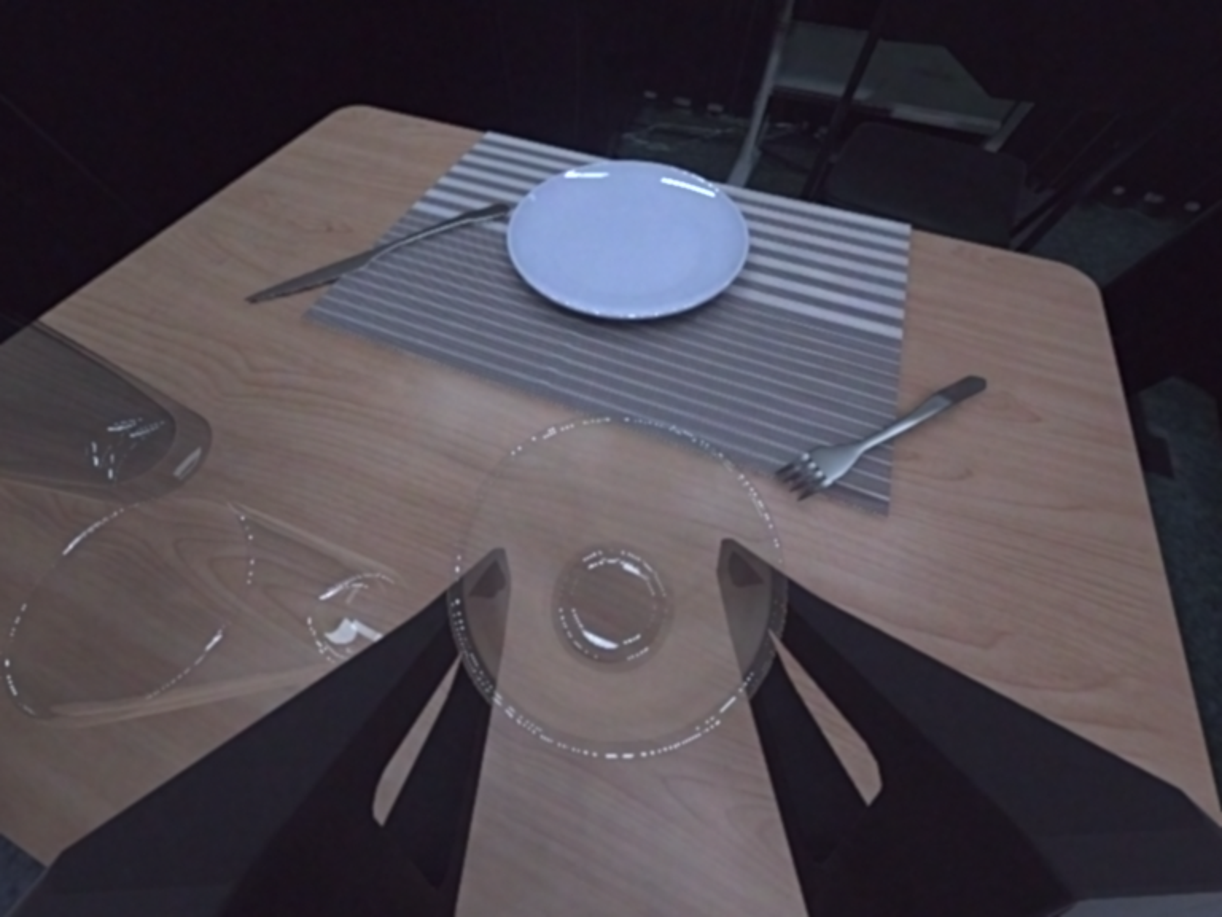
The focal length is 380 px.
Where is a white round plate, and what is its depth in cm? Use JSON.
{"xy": [602, 230], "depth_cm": 34.1}
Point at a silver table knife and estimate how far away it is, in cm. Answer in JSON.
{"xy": [459, 220], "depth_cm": 34.7}
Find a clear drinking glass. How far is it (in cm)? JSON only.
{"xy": [108, 629], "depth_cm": 12.2}
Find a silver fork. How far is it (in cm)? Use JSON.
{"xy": [840, 459], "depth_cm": 24.3}
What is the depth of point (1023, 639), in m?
0.203
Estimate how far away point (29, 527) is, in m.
0.228
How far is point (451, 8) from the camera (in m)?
1.262
